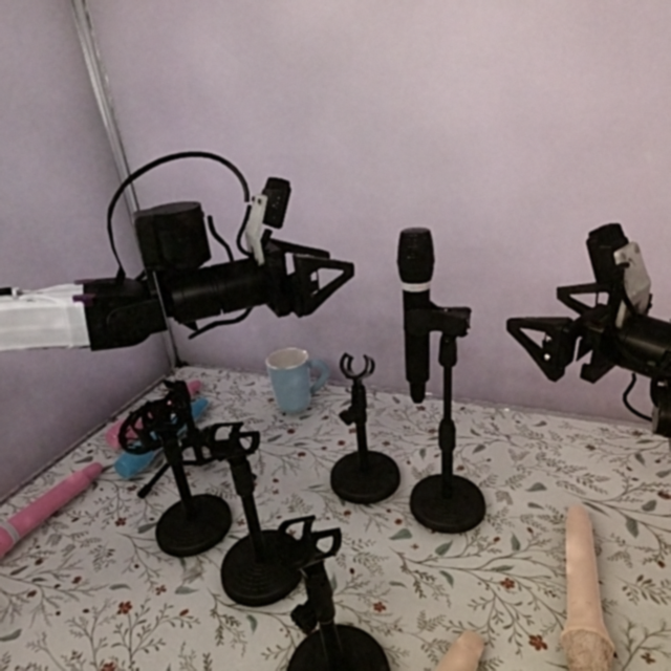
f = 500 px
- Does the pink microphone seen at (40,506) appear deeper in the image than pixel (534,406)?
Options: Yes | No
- No
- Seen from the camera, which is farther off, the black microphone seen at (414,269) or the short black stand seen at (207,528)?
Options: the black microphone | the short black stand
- the short black stand
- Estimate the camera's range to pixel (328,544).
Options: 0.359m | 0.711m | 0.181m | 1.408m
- 0.711m
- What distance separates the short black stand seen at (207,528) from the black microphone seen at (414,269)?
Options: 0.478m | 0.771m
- 0.478m
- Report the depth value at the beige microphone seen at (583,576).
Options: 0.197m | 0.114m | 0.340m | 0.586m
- 0.586m
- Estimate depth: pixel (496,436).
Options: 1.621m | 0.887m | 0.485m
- 0.887m
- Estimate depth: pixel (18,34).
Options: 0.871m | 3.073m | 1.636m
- 0.871m
